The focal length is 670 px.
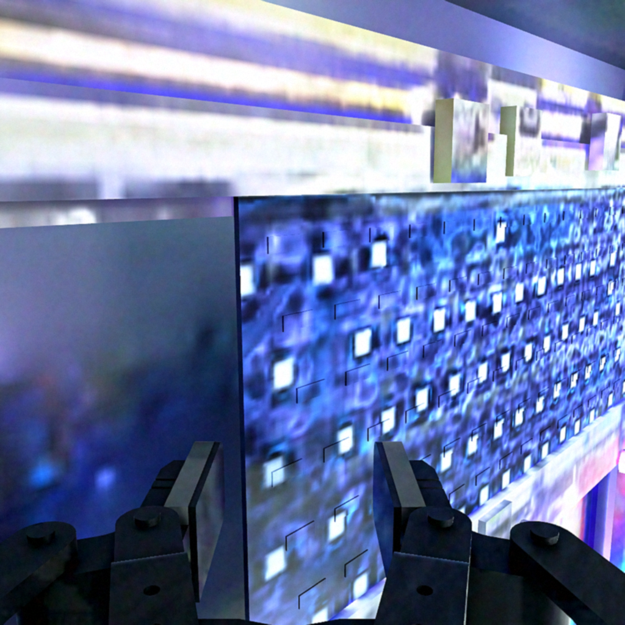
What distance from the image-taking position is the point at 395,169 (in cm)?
18.8

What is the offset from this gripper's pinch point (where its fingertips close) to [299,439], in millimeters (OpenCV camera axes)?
(0, -11, 4)

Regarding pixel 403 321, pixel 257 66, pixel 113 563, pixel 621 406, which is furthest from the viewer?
pixel 621 406

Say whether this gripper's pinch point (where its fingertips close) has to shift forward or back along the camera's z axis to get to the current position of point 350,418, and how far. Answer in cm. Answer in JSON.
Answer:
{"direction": "forward", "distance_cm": 1.9}

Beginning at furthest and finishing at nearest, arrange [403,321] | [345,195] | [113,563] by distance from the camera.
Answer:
1. [403,321]
2. [345,195]
3. [113,563]

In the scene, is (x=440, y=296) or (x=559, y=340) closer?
(x=440, y=296)

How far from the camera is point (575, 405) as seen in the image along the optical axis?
0.33 metres

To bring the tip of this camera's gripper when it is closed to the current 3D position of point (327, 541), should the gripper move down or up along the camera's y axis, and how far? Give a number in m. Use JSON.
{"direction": "down", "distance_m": 0.020}

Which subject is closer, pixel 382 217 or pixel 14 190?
pixel 14 190

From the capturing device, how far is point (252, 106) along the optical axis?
14.5 centimetres

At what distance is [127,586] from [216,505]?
0.205ft

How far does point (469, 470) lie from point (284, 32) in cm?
16.9

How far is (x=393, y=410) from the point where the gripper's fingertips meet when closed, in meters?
0.05

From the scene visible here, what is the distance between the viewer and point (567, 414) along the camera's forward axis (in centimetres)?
32.2

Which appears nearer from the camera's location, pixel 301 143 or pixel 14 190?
pixel 14 190

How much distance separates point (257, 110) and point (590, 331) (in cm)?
24.3

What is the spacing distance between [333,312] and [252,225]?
0.04 metres

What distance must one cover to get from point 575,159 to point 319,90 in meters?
0.16

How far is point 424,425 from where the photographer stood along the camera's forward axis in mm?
220

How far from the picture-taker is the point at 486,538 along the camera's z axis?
13.2cm

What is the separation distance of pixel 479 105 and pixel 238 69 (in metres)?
0.09

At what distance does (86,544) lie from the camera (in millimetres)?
130

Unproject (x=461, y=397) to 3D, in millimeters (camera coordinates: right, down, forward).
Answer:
(53, 30, 238)

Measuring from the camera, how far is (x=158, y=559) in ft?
0.35

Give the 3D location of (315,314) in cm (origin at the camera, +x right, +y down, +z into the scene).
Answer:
(0.1, 0.0, 17.2)

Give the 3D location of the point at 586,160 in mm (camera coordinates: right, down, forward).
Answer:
(121, -67, 296)

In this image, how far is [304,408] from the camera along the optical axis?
0.568ft
